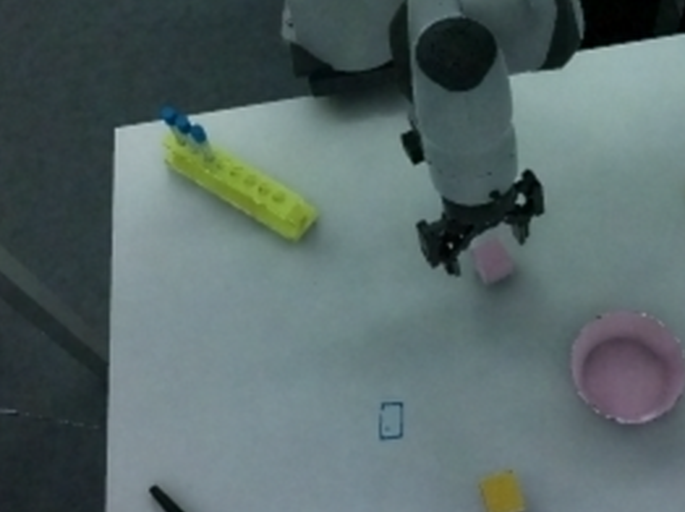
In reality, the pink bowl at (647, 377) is 4.6 inches wide.
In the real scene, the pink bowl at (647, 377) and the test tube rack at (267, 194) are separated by 19.0 inches, point to point.
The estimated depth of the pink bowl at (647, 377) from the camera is 41.5 inches.
